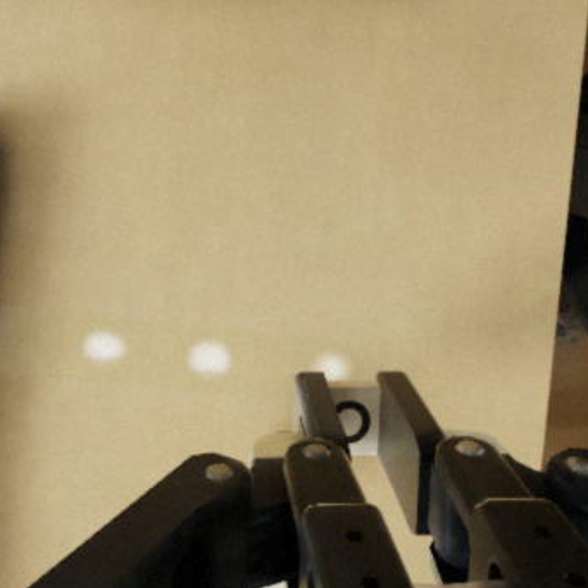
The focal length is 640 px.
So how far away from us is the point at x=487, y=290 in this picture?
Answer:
0.203 m
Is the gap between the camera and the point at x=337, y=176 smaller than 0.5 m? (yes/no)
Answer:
yes
